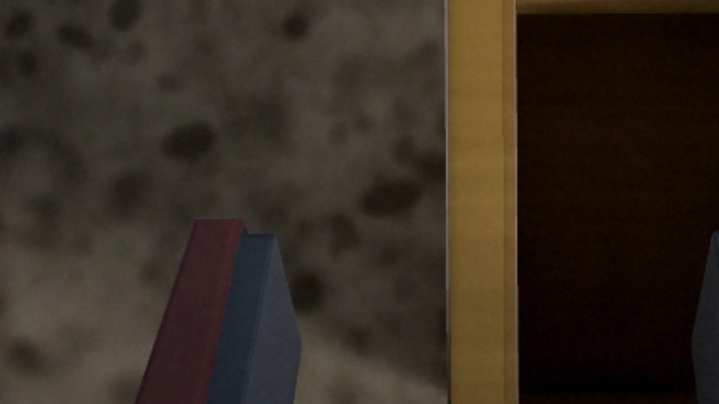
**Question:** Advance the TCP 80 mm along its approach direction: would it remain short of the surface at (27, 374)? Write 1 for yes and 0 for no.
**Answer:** 0

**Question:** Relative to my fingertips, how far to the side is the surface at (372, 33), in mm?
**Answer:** 28 mm left

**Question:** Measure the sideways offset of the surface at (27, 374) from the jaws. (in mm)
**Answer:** 97 mm left

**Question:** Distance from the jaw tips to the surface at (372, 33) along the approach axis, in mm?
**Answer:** about 109 mm

